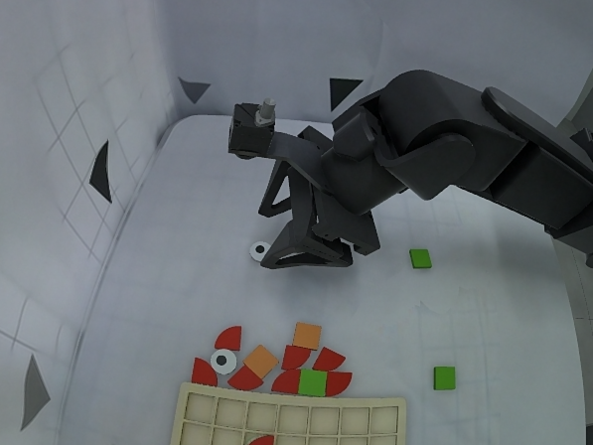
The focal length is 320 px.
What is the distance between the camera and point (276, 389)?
0.847 feet

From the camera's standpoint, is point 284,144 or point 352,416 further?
point 352,416

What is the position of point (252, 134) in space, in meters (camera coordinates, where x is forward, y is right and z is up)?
(0.180, -0.026, 0.052)

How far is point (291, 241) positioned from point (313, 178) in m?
0.05

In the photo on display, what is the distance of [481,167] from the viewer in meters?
0.20

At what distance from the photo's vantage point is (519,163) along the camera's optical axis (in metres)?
0.20

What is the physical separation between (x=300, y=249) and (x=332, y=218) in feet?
0.11

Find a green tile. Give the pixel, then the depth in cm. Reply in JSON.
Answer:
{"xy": [422, 259], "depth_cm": 35.6}

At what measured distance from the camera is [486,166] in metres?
0.20

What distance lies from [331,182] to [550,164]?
0.572ft

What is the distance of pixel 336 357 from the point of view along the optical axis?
0.28 m

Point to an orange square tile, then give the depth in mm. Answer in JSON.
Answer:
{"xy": [308, 337], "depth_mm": 291}

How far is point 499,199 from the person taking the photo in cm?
22.2

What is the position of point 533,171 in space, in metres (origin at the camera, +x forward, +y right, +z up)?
(0.192, 0.182, 0.040)

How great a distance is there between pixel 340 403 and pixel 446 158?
226 mm

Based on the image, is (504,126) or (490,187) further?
(490,187)

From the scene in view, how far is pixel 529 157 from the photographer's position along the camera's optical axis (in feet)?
0.62

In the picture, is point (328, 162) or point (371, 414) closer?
point (328, 162)

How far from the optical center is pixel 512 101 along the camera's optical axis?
7.44 inches
